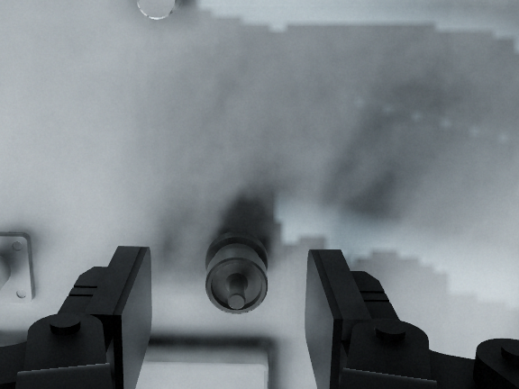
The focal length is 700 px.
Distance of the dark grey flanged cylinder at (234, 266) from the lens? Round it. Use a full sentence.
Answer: The dark grey flanged cylinder at (234, 266) sits 6 inches from the camera.
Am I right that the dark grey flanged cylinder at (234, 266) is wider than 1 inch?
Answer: no
